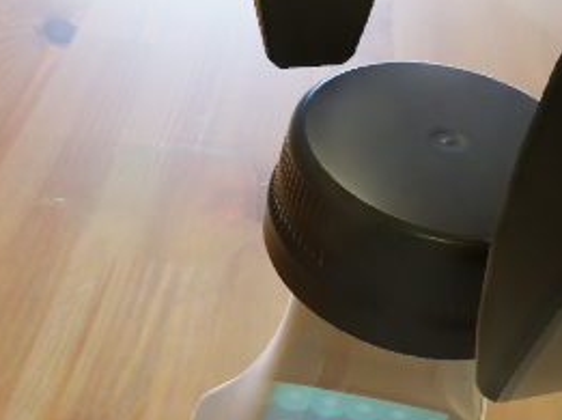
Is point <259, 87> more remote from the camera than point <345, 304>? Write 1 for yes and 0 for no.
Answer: 1
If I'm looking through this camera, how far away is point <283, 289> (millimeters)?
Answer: 362
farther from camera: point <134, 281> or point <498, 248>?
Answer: point <134, 281>
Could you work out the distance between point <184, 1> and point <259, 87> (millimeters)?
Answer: 107
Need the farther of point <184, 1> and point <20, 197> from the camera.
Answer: point <184, 1>
